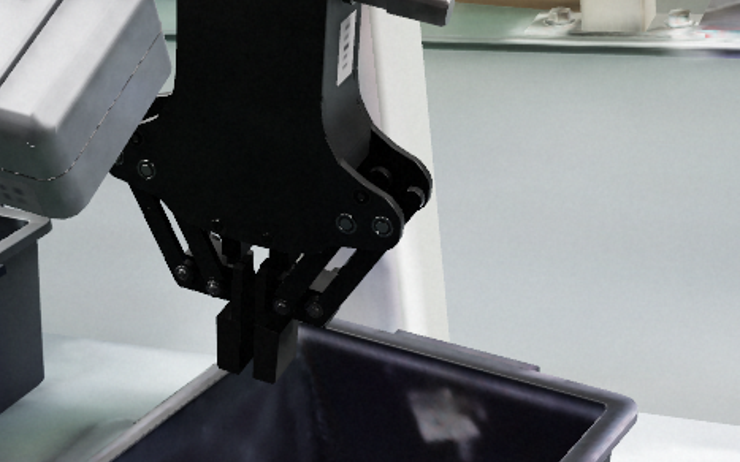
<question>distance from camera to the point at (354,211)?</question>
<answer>About 0.376 metres from the camera.</answer>
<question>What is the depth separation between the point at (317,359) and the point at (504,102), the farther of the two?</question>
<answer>The gap is 0.388 metres.</answer>
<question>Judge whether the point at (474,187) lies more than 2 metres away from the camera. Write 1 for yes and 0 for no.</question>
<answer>0</answer>
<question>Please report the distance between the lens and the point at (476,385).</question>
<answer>The point at (476,385) sits about 0.450 metres away.</answer>
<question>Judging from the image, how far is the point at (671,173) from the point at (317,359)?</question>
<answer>Roughly 0.333 metres.</answer>
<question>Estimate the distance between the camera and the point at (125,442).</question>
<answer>I'd say 0.425 metres.</answer>
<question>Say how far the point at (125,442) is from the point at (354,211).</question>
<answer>roughly 0.108 metres</answer>
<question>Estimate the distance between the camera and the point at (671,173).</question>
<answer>That's 0.759 metres.</answer>
